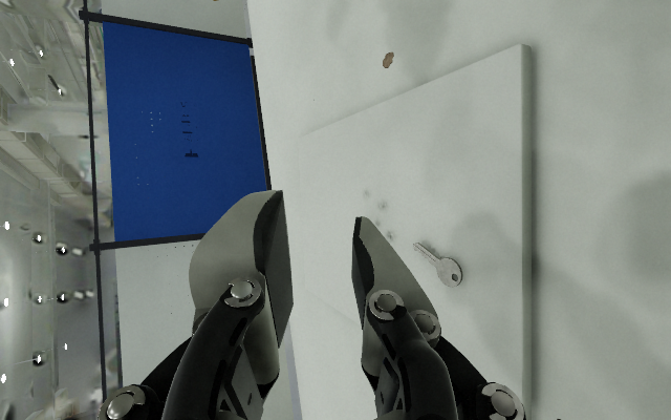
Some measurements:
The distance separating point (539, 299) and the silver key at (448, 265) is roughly 5.2 centimetres.
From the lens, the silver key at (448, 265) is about 20.4 centimetres away.
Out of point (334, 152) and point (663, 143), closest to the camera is point (663, 143).
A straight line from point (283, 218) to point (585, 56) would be 14.8 centimetres long.
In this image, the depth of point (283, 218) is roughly 10.4 centimetres.
